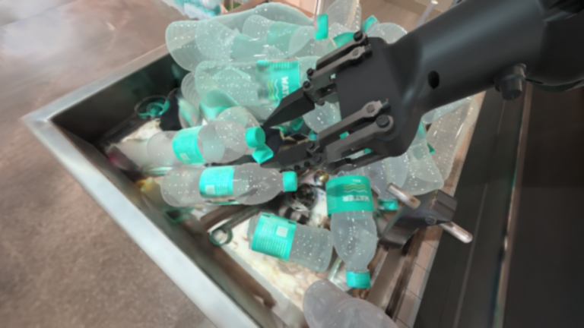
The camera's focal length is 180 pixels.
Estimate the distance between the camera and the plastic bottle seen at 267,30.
25.2 cm.

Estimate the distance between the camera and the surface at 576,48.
7.1 cm.

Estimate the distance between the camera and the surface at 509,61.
8.2 cm.

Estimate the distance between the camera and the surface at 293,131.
41.5 cm.

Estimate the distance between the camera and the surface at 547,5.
7.0 cm.

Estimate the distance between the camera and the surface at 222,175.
26.9 cm.

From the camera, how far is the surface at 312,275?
29.3 cm.

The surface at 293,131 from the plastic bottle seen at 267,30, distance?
20.1 cm.

